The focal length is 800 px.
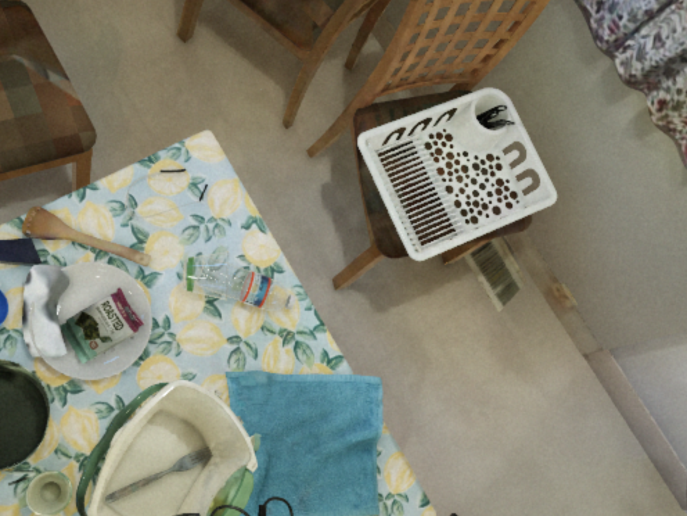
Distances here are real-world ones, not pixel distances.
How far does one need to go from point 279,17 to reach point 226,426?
4.027 feet

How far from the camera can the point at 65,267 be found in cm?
145.0

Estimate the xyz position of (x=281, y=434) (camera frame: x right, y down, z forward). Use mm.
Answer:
(-119, 341, 1526)

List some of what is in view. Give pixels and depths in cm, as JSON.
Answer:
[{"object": "white dish rack", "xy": [369, 143], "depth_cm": 199.0}, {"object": "cream bin", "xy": [171, 412], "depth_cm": 146.0}]

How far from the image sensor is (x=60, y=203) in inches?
59.23

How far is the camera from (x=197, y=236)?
62.05 inches

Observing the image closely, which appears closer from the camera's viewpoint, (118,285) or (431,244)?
(118,285)

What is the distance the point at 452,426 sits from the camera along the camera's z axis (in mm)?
2457

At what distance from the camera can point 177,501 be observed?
1.430 metres

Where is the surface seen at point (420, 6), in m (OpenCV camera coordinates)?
(0.166, -0.549, 1.787)

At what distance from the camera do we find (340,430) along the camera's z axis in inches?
61.61

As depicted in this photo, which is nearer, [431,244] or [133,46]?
[431,244]

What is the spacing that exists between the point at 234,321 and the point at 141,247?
0.231 m

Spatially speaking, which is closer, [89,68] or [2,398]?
[2,398]

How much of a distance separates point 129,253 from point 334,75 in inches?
52.36

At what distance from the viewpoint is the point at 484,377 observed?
2.535 metres

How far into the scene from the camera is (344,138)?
2595 millimetres

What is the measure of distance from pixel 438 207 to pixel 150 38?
1076 mm
